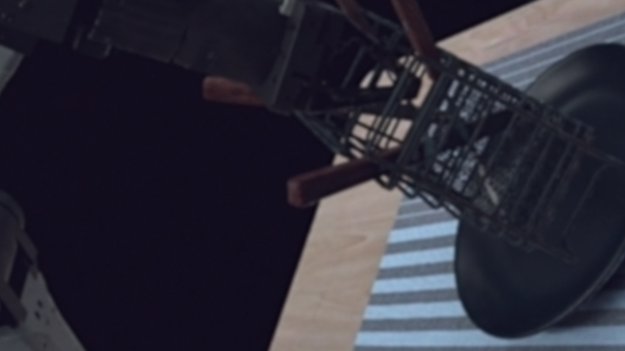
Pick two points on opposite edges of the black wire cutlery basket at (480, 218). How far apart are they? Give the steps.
Physical span: about 8.2 cm
Edge pixels: (427, 204), (496, 76)
Span in pixels = sqrt((496 - 427)^2 + (204 - 76)^2) = 145 px
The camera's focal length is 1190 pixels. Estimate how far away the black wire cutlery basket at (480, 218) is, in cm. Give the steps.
Depth = focal length * physical span / span in pixels = 1190 * 8.2 / 145 = 67.3 cm
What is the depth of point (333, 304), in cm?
106.4
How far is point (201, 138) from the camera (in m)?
2.066
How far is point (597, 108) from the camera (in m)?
0.814
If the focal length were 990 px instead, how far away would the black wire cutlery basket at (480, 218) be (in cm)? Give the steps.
Depth = focal length * physical span / span in pixels = 990 * 8.2 / 145 = 56.0 cm
